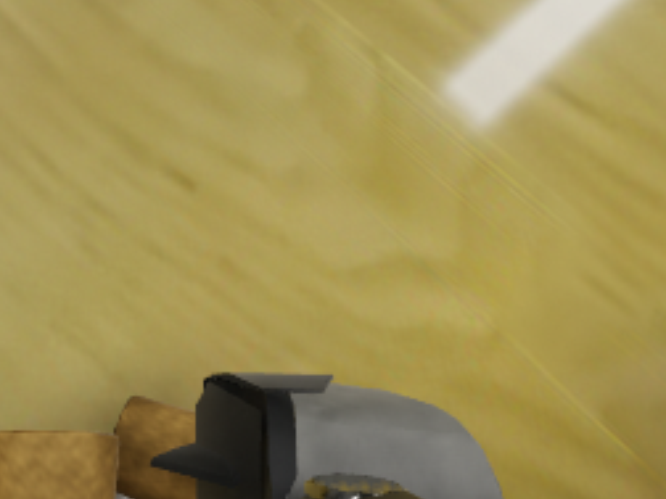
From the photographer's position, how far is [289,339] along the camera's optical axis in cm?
17.7

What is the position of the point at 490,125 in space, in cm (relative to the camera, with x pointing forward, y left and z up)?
(21.1, -3.2, 2.8)

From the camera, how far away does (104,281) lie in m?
0.170

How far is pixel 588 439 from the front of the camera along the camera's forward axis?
0.186 m

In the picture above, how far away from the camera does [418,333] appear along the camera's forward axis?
0.185 m

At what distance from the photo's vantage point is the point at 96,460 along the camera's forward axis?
11.9cm

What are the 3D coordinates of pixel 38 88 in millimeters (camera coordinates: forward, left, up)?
(184, 68, 38)

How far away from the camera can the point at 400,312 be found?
18.6cm

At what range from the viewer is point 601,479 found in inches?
7.22

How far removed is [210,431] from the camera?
0.301ft

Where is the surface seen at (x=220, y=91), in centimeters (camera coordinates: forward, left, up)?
(19.6, 2.7, 3.7)

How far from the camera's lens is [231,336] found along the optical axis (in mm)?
173
